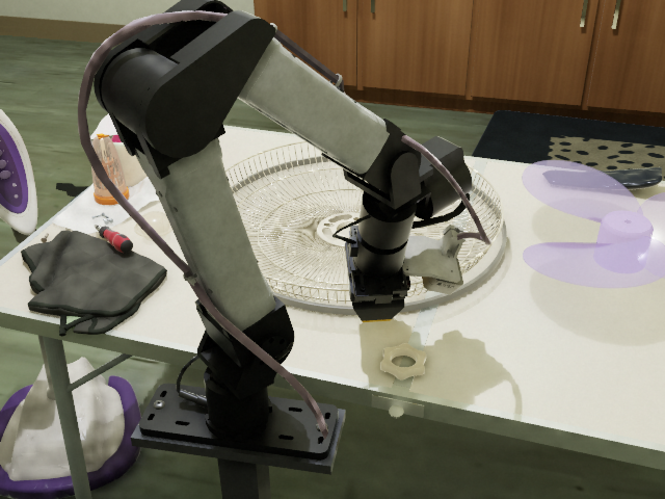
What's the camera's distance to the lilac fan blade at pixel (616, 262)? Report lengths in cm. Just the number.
99.0
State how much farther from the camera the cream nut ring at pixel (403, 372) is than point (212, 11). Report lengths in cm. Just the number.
25.5
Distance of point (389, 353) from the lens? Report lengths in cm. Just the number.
92.7
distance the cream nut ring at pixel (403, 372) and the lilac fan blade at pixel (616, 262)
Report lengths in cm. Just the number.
31.6
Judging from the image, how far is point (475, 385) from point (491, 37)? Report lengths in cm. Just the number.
204.0
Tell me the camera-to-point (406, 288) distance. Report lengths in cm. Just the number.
87.1
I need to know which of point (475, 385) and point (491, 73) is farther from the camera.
point (491, 73)
